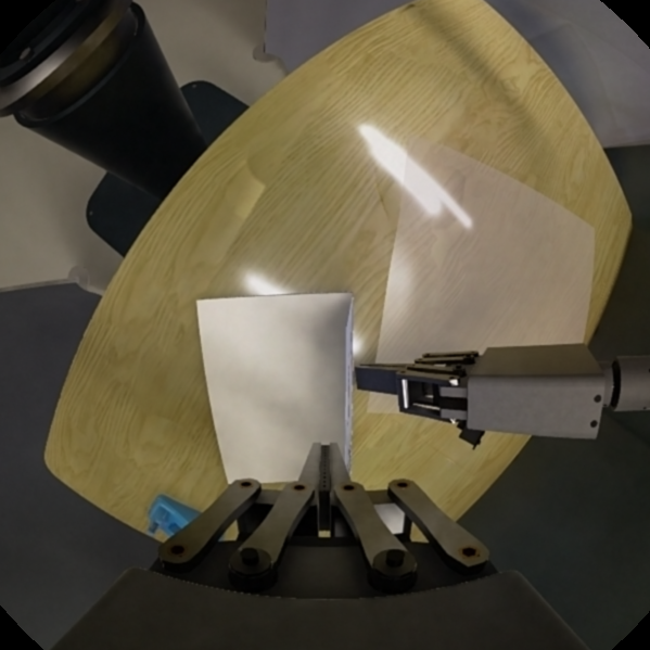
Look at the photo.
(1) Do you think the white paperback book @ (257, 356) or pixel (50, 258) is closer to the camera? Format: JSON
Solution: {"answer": "white paperback book @ (257, 356)"}
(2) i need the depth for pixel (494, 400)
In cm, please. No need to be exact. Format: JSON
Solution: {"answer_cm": 16}
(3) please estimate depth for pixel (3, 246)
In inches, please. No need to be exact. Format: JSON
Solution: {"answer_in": 28}
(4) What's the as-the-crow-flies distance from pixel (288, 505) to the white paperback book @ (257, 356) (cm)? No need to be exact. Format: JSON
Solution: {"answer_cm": 20}
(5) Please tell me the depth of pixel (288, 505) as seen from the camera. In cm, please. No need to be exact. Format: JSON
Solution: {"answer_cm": 8}
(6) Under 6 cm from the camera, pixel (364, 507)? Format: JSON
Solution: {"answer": false}
